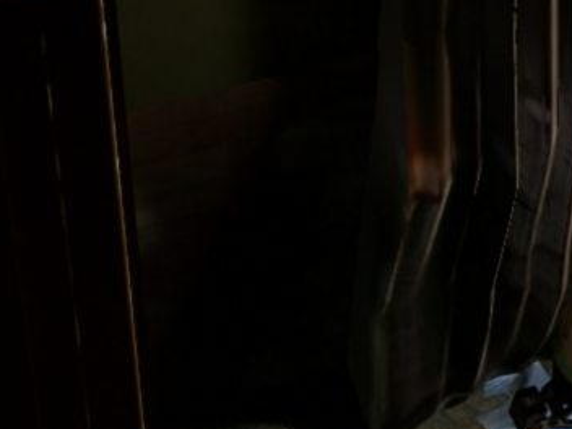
Pixel 26,186 has a depth from the camera of 3.18m.
Seen from the camera, pixel 72,169 lies at a depth of 3.16m.
From where the picture was taken, pixel 69,31 is about 3.02m away.
The actual distance between pixel 47,189 and pixel 85,10 is close to 0.22m.
In this image, the depth of pixel 10,332 is roughly 3.32m.
Pixel 23,47 has a depth from the camera of 3.03m.
Going straight from pixel 10,332 to pixel 23,47 covers 0.36m.
